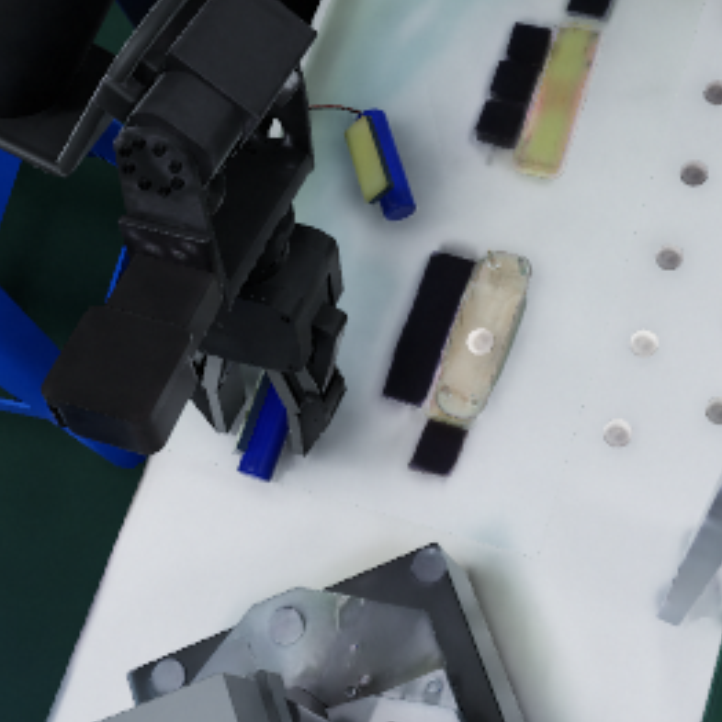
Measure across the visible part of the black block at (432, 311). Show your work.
Actual size ≈ 8.8 cm
Endpoints: (401, 401), (452, 256)
Apparent size = √((452 − 401)² + (401 − 256)²) = 154 px
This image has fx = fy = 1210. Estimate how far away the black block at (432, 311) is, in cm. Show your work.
Depth = focal length × actual size / apparent size = 1210 × 8.8 / 154 = 69.1 cm
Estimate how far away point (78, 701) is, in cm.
64.4
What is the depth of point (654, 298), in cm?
65.8
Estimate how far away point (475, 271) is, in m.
0.677
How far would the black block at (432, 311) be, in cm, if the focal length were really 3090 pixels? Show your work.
Depth = focal length × actual size / apparent size = 3090 × 8.8 / 154 = 176.6 cm
